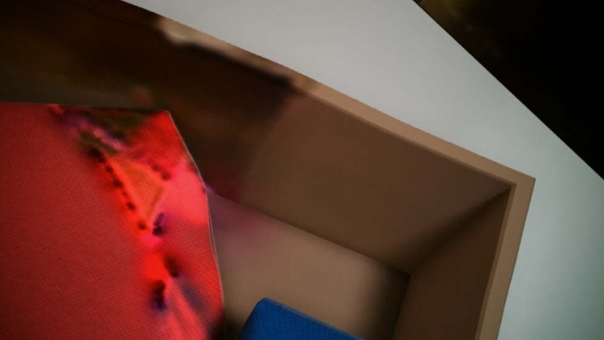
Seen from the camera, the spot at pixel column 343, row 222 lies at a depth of 0.350m.
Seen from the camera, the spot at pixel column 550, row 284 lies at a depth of 0.382m.
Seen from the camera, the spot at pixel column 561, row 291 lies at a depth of 0.382m.
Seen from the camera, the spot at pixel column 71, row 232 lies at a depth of 0.308m.
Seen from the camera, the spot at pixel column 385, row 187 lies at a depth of 0.331m.
